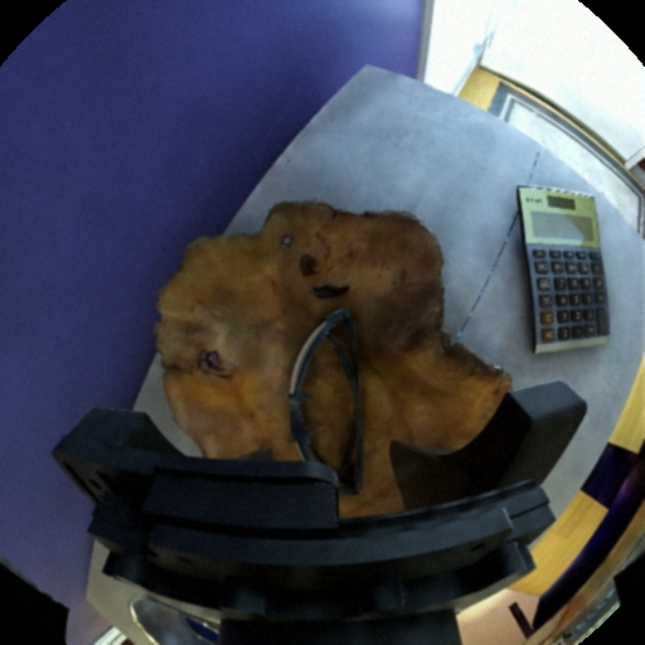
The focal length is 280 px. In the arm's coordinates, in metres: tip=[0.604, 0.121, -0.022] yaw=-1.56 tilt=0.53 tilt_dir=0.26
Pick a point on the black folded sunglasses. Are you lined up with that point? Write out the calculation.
Black folded sunglasses: at (299, 373)
Where the gripper would land: (341, 424)
Offset right in the picture ≈ -0.018 m
Offset up in the picture ≈ 0.045 m
Picture right, in the arm's axes = (cos(yaw), sin(yaw)) = (cos(-1.56), sin(-1.56)) = (0.011, -1.000)
Picture up, in the arm's axes = (-sin(yaw), cos(yaw)) = (1.000, 0.011)
Move = offset right × picture right + offset up × picture up = -0.018 × (0.011, -1.000) + 0.045 × (1.000, 0.011) = (0.045, 0.018) m
New position = tip + move = (0.604, 0.121) + (0.045, 0.018) = (0.649, 0.139) m
Distance to move = √(0.045² + 0.018²) = 0.048 m
Lined up (within 0.02 m)? 0.048 ≥ 0.02, so no
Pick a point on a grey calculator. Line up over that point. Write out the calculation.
Grey calculator: at (582, 306)
Where the gripper would land: (341, 424)
Offset right in the picture ≈ 0.223 m
Offset up in the picture ≈ 0.075 m
Picture right, in the arm's axes = (cos(yaw), sin(yaw)) = (cos(-1.56), sin(-1.56)) = (0.011, -1.000)
Picture up, in the arm's axes = (-sin(yaw), cos(yaw)) = (1.000, 0.011)
Move = offset right × picture right + offset up × picture up = 0.223 × (0.011, -1.000) + 0.075 × (1.000, 0.011) = (0.077, -0.222) m
New position = tip + move = (0.604, 0.121) + (0.077, -0.222) = (0.681, -0.101) m
Distance to move = √(0.077² + (-0.222)²) = 0.235 m
Already lined up (within 0.02 m)? 0.235 ≥ 0.02, so no
